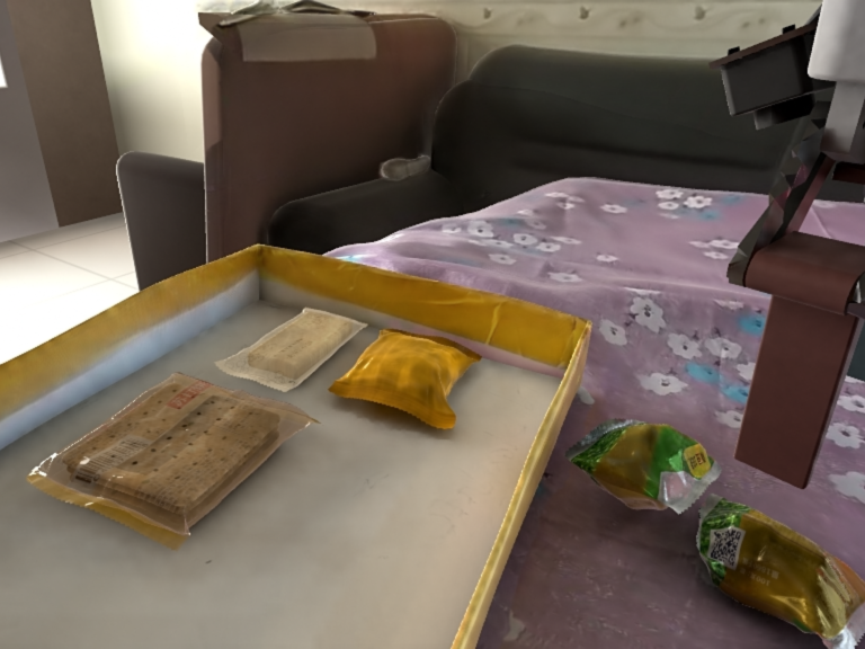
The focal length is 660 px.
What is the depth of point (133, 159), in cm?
185.0
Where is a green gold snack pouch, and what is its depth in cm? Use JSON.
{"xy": [751, 565], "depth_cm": 24.2}
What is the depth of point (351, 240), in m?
1.46
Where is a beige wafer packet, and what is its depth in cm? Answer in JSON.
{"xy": [287, 355], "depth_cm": 35.8}
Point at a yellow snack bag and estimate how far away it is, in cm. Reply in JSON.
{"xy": [426, 387], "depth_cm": 33.1}
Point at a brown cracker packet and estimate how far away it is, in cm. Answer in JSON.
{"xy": [189, 471], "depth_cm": 26.1}
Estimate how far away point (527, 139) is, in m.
1.67
